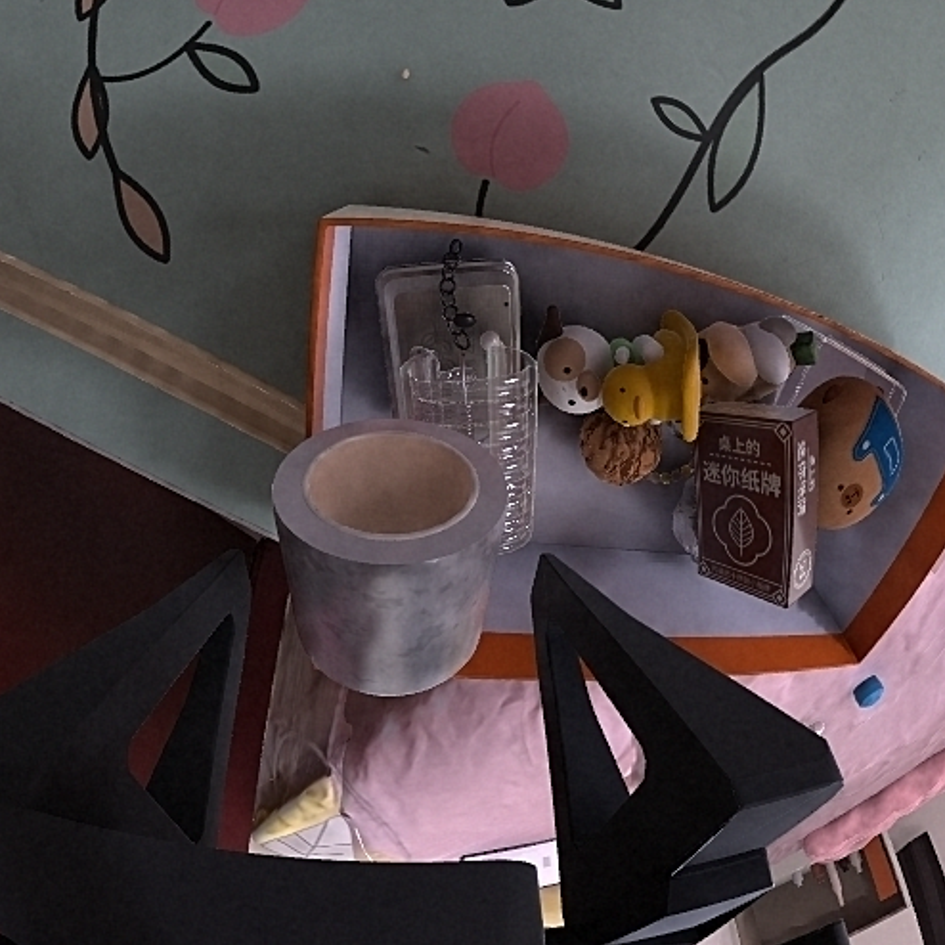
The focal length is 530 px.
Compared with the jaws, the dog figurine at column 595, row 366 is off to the right.
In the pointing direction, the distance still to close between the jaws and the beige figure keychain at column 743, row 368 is 0.046 m.
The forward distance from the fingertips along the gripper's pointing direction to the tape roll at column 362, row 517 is 0.013 m.
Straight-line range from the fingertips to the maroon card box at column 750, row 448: 0.116 m.
